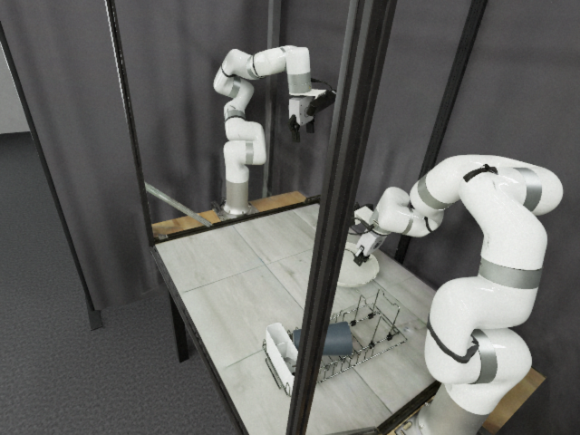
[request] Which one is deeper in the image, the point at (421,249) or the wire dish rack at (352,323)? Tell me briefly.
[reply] The point at (421,249) sits farther back.
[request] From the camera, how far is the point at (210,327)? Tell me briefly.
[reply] Somewhere near 0.953 meters.
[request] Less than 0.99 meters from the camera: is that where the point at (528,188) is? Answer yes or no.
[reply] Yes
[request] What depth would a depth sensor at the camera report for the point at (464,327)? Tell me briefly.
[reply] Around 0.535 meters.
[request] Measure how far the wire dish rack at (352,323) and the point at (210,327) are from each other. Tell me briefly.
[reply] Estimated: 0.417 meters.
